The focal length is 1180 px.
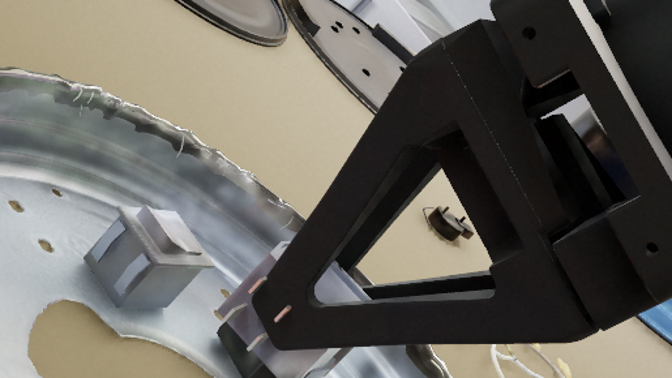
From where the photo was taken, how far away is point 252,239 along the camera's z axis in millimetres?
445

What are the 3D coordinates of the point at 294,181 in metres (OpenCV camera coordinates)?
(-0.020, -0.003, 0.573)

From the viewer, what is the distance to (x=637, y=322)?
34.11 inches

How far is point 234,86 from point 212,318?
23.1cm

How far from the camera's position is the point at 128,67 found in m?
0.53

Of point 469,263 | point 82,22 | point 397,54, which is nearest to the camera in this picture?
point 82,22

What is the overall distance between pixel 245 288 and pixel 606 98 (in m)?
0.11

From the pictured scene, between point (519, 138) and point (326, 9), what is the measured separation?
0.68 m

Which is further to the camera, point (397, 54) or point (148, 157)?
point (397, 54)

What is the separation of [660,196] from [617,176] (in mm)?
698

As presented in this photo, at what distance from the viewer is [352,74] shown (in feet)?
2.65

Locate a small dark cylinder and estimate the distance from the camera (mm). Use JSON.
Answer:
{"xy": [457, 227], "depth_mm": 679}

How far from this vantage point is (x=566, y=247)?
0.23 meters

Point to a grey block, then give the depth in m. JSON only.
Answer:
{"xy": [158, 252], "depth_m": 0.361}

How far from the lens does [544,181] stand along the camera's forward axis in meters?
0.24

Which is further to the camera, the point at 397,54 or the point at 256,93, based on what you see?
the point at 397,54

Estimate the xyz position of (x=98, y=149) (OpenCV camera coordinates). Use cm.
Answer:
(-8.2, -1.4, 41.0)

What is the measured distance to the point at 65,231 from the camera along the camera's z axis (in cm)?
38.1

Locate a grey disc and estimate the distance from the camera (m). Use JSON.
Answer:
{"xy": [346, 42], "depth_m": 0.867}

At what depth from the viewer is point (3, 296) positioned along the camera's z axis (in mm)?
330
